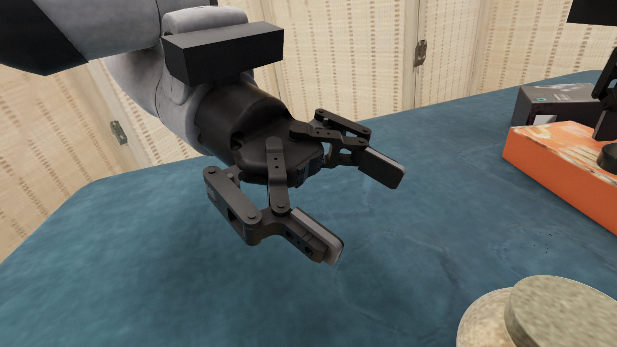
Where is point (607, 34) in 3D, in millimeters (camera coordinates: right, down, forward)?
(853, -395, 730)

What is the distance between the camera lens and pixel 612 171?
0.897ft

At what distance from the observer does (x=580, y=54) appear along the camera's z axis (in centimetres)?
78.7

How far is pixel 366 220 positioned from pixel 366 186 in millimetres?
82

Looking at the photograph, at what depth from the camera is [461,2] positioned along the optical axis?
2.582 ft

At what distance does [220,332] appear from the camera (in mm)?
248

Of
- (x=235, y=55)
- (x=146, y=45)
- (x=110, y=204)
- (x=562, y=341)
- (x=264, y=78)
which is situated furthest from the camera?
(x=264, y=78)

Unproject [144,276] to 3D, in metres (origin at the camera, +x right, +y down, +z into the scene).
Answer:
(-0.205, 0.129, 0.325)

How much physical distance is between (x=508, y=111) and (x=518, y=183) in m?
0.306

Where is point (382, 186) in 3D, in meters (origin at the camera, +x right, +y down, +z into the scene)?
(0.118, 0.021, 0.409)

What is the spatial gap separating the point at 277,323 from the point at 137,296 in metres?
0.176

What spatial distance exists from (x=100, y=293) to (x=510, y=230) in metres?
0.492

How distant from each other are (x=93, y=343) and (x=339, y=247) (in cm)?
28.7

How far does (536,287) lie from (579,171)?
24.8cm

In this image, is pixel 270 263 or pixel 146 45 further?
pixel 270 263

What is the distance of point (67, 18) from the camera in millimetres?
167

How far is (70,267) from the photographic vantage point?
36.1 centimetres

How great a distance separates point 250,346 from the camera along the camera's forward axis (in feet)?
0.763

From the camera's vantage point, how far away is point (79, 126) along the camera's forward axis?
2.005 ft

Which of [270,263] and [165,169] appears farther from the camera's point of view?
[165,169]

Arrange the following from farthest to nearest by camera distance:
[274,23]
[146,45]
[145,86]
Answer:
[274,23] > [145,86] > [146,45]

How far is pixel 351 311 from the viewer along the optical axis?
24.5cm

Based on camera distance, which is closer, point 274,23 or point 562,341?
point 562,341
